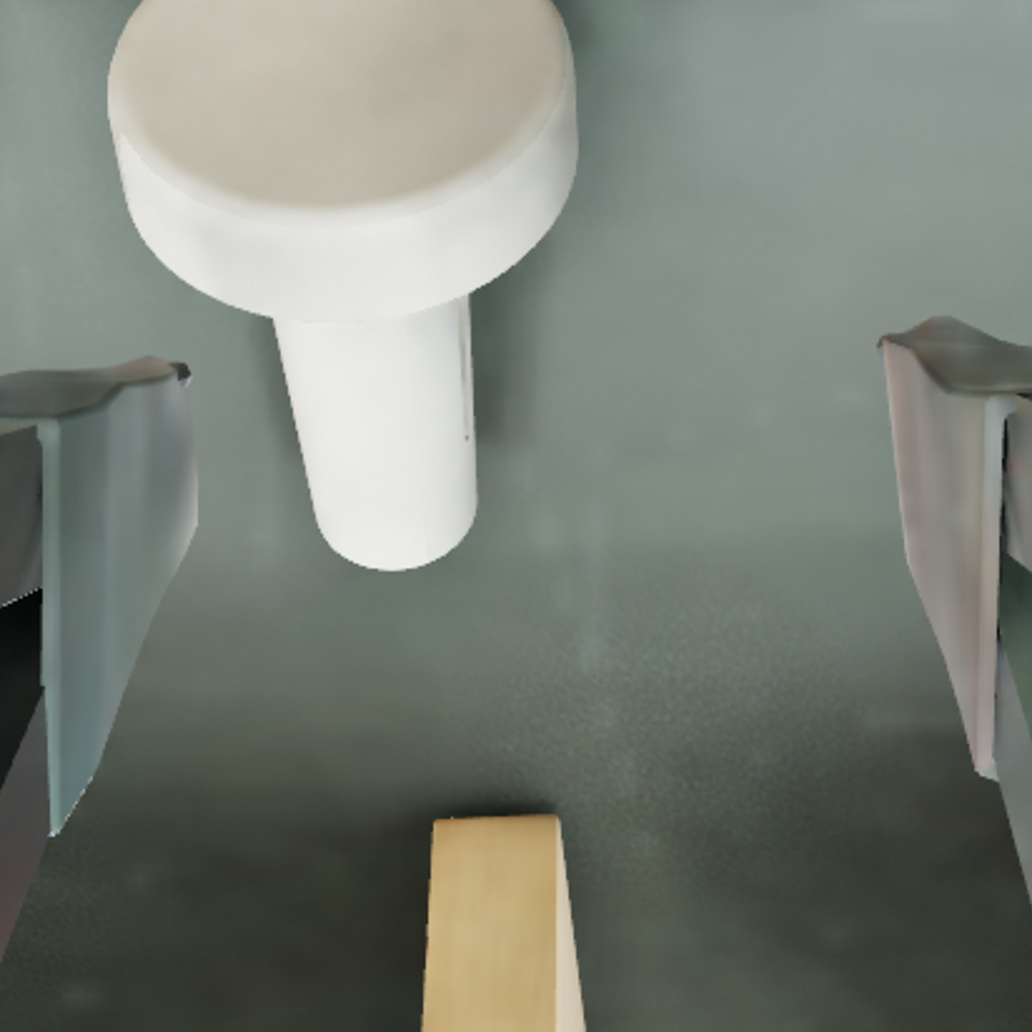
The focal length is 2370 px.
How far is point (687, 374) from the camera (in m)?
0.213
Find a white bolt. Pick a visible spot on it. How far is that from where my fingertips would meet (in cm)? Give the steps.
Where the fingertips would meet: at (535, 386), depth: about 16.1 cm
White bolt: at (399, 58), depth: about 17.1 cm
Ahead = object depth - fingertip depth = 17.1 - 16.1 = 1.0 cm
Right of the fingertips: about -1.0 cm
Down from the fingertips: about -2.3 cm
Total distance = sqrt(ahead^2 + right^2 + down^2) = sqrt(1.0^2 + (-1.0)^2 + (-2.3)^2) = 2.7 cm
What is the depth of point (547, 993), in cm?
22.8
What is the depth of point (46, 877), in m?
0.254
